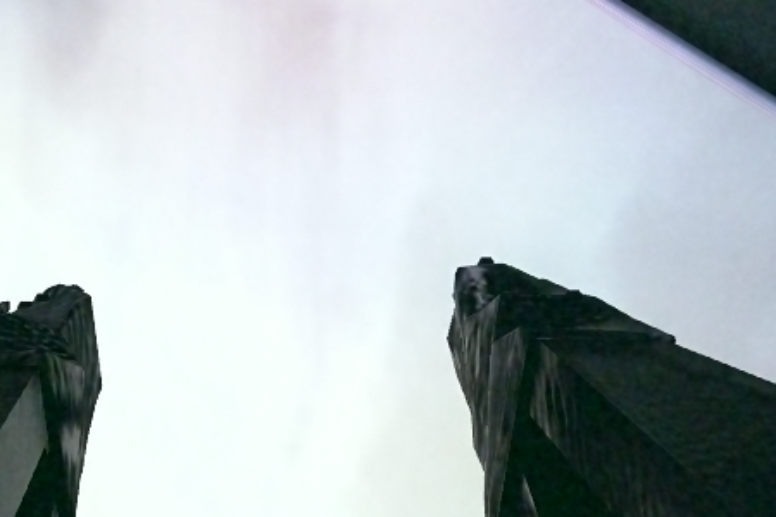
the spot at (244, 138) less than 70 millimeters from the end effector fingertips no
